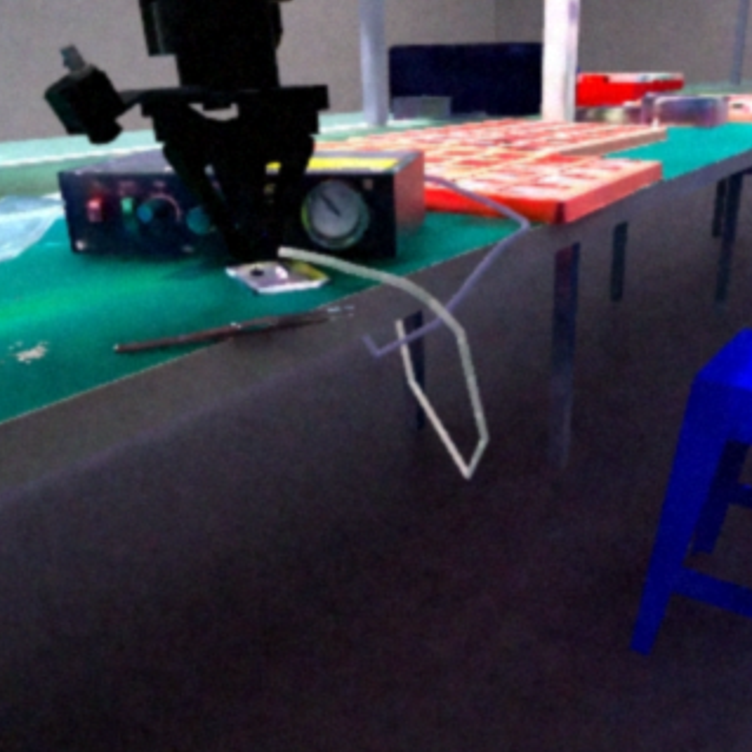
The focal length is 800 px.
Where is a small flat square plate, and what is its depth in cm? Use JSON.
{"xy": [262, 284], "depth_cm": 49.9}
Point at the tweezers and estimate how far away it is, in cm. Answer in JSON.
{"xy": [192, 338], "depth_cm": 39.3}
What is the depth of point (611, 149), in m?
1.213
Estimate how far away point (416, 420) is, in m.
2.120
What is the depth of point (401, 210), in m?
0.566
